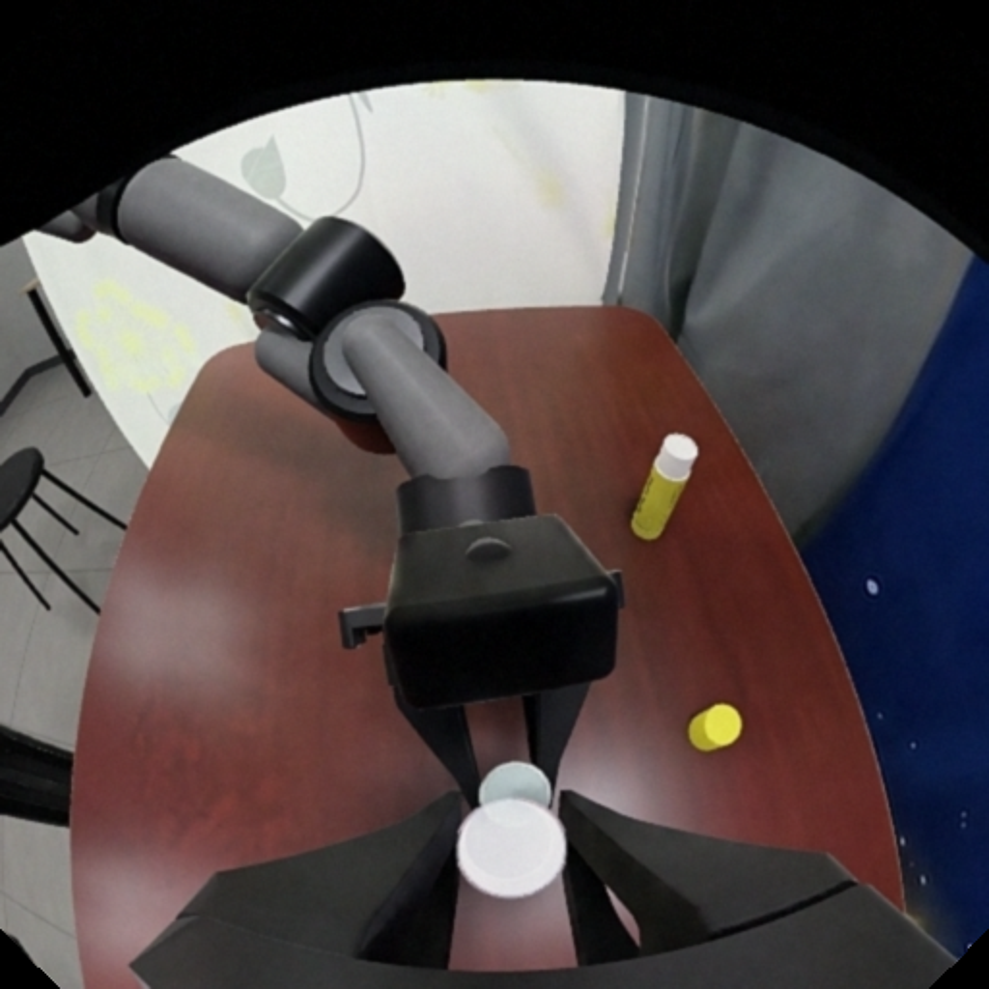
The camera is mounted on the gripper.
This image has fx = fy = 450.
Looking at the gripper, is the yellow cylinder @ 704,729 off to its left or its right? Answer: Right, that's it.
Which direction and how far sideways to align the fingertips with the yellow glue stick @ 651,520? Answer: That's 11 cm right.
Using the camera on my hand, how far up or down is the yellow glue stick @ 651,520 from where I point? Answer: Looks like 8 cm up.
Would the yellow glue stick @ 651,520 remain out ahead of the end effector after it moves 12 cm forward? Answer: yes
Along the gripper's pointing direction, how far is the fingertip plane from the yellow cylinder @ 704,729? Answer: I'd say 13 cm.
